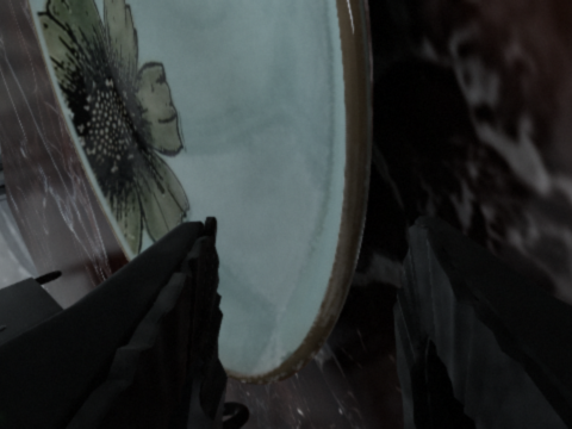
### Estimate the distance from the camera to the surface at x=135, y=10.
8.5 inches or so.

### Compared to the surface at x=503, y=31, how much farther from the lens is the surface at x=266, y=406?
Estimated 5.7 inches.

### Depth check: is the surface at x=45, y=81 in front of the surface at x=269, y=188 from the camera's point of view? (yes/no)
no

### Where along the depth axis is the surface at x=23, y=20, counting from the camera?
The camera is 15.4 inches from the surface at x=23, y=20.

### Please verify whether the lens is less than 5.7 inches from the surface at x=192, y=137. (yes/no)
no

